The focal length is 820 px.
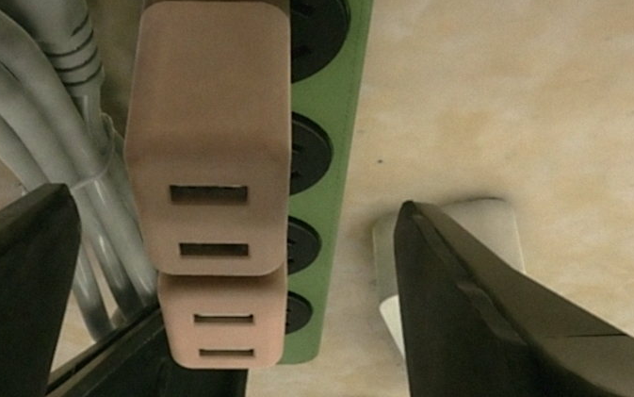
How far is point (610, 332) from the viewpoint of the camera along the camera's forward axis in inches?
3.55

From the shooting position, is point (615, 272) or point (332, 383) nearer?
point (615, 272)

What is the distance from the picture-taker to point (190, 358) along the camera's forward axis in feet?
0.610

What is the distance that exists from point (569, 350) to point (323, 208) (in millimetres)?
144

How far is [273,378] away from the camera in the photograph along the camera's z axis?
0.412 m

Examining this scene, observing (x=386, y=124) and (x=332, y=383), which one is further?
(x=332, y=383)

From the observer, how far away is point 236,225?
0.139 metres

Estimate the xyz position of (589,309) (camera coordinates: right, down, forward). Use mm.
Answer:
(115, 47, 352)

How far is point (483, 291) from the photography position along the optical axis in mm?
103

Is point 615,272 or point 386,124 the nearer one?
point 386,124

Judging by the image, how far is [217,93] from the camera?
0.420 feet

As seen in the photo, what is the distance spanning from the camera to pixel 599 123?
0.246 m

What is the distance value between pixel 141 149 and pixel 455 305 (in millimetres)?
52

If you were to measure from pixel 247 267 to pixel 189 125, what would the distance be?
0.037 m

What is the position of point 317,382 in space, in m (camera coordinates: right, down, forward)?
(0.000, 0.094, 0.417)

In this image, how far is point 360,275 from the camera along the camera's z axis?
0.322 meters

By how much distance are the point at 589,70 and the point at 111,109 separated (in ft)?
0.439
